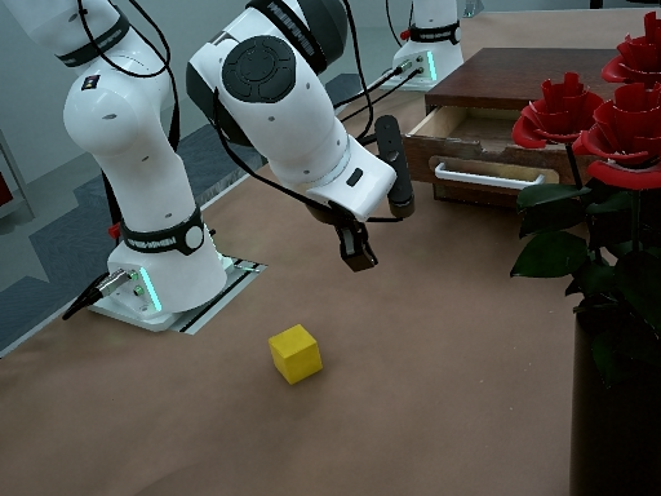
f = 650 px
The direct distance between the yellow block near x=301, y=354 and the rose bouquet near x=629, y=234 works out to 500 mm.
The real-world distance between point x=447, y=337 and point x=233, y=119 is approximately 448 mm.
Seen from the camera, of the rose bouquet near x=629, y=234 and the yellow block near x=301, y=354 the further one is the yellow block.
Point x=447, y=337 lies at roughly 904 mm from the camera.
